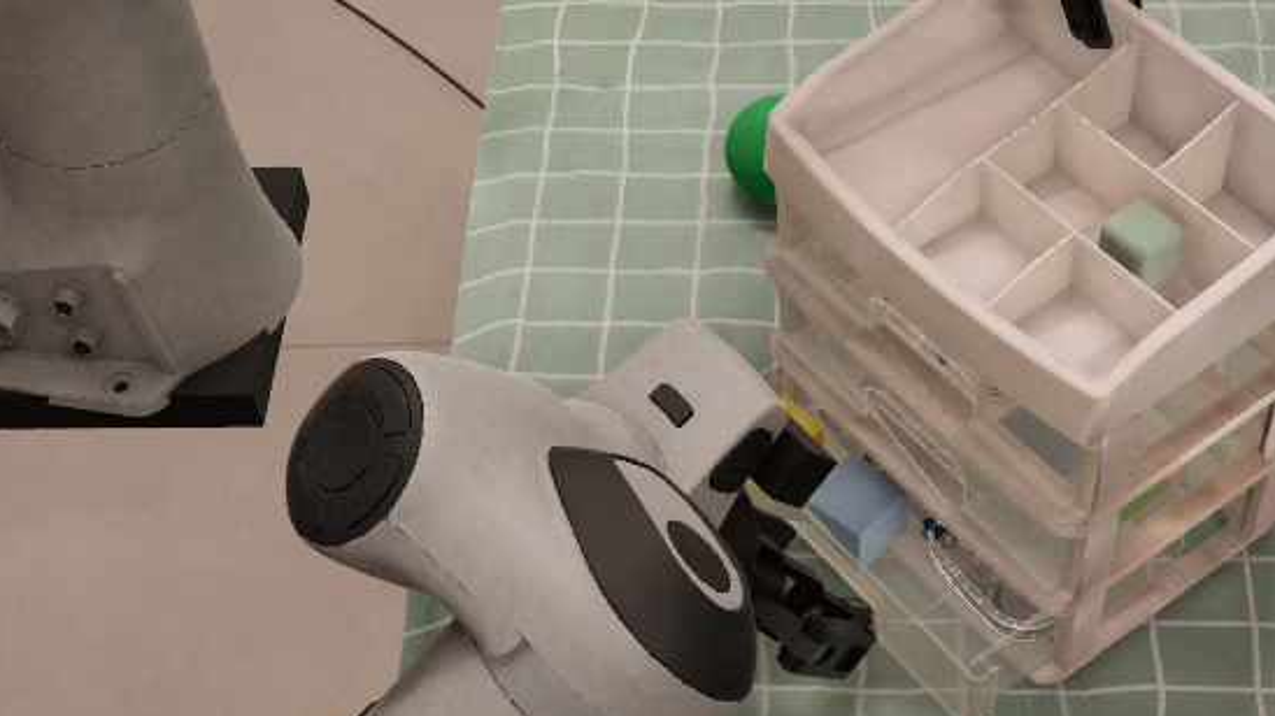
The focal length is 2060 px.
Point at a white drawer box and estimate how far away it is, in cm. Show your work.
Location: (989, 275)
Endpoints: (793, 525), (1263, 96)
Size in the image = sqrt((1263 - 793)^2 + (525 - 96)^2) = 636 px
Actual size ≈ 28.9 cm
Distance = focal length * actual size / size in the image = 2060 * 28.9 / 636 = 93.6 cm
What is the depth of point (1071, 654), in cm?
96.6
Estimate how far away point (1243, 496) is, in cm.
103.7
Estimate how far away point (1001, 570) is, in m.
0.943
